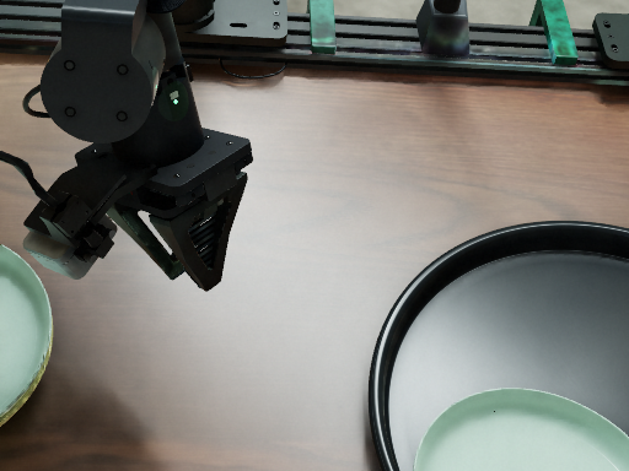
- distance camera to point x=344, y=290: 85.1 centimeters
- depth at point x=133, y=217: 68.0 centimeters
- more remote of point x=587, y=25 and point x=591, y=347: Point x=587, y=25
- point x=344, y=290 ↔ point x=165, y=27 distance: 31.2 centimeters
- point x=165, y=27 depth estimate: 61.0 centimeters
- point x=530, y=407 depth value: 78.2 centimeters
